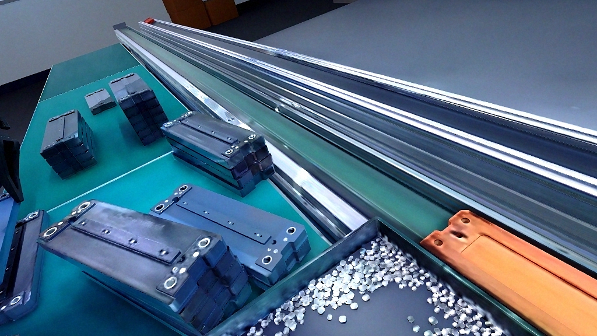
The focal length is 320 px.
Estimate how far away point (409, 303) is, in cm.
20.6
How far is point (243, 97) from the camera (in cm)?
59.5
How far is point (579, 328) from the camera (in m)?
0.175
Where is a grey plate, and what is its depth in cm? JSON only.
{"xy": [97, 227], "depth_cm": 25.2}
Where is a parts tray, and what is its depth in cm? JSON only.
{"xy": [386, 321], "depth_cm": 20.0}
